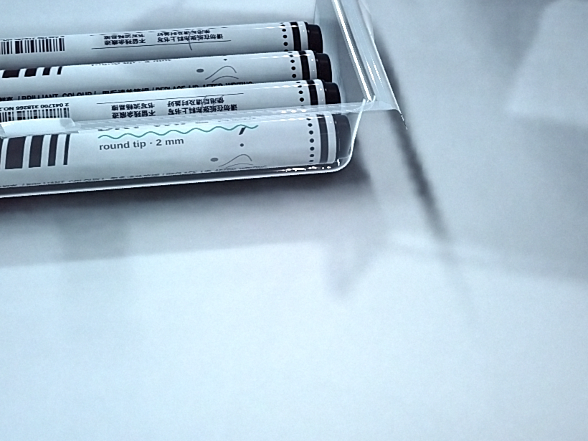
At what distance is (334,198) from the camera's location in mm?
418

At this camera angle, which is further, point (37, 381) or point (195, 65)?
point (195, 65)

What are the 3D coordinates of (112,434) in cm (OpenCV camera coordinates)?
(-4.5, 5.3, 34.9)

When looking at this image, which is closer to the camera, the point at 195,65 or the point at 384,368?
the point at 384,368

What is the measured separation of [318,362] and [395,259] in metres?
0.045

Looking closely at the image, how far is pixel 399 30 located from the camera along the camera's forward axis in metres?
0.484

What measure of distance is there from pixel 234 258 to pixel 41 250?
54 millimetres

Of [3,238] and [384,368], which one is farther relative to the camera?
[3,238]

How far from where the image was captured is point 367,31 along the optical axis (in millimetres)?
424

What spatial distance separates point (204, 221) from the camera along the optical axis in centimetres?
40.8

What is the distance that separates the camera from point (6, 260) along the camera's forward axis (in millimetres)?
393

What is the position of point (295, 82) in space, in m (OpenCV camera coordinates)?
(0.001, -0.042, 0.430)

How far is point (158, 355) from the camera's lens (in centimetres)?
36.9

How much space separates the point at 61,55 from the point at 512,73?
0.483 ft

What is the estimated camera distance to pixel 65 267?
39.2cm

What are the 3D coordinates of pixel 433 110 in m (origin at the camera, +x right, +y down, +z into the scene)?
(0.044, -0.035, 0.452)

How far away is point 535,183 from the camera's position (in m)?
0.427

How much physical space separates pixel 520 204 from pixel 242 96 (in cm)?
8.9

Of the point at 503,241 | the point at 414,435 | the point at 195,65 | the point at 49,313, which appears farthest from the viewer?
the point at 195,65

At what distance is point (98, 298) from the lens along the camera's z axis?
0.384 meters

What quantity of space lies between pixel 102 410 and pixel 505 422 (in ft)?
0.332

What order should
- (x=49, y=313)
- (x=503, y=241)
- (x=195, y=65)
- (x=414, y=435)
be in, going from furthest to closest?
(x=195, y=65) > (x=503, y=241) > (x=49, y=313) > (x=414, y=435)

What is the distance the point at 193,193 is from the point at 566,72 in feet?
0.448
